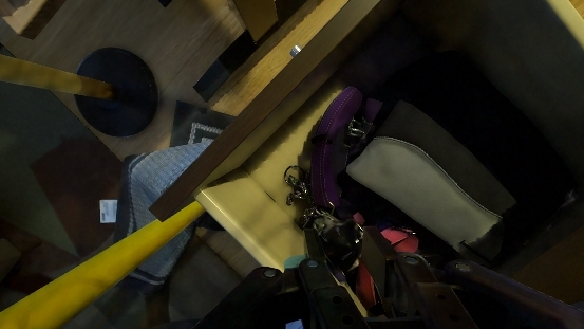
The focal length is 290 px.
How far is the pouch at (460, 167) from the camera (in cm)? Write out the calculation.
Actual size ~ 22.5 cm
Edge pixels: (378, 87), (523, 229)
Apparent size = sqrt((523 - 378)**2 + (229 - 87)**2) = 203 px
Distance = focal length * actual size / apparent size = 290 * 22.5 / 203 = 32.1 cm
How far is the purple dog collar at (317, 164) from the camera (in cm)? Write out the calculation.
Actual size ~ 14.9 cm
Edge pixels: (305, 222), (330, 103)
Apparent size = sqrt((330 - 305)**2 + (222 - 103)**2) = 122 px
Distance = focal length * actual size / apparent size = 290 * 14.9 / 122 = 35.4 cm
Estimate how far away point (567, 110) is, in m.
0.26
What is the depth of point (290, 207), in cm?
40.5
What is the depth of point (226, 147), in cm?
21.5
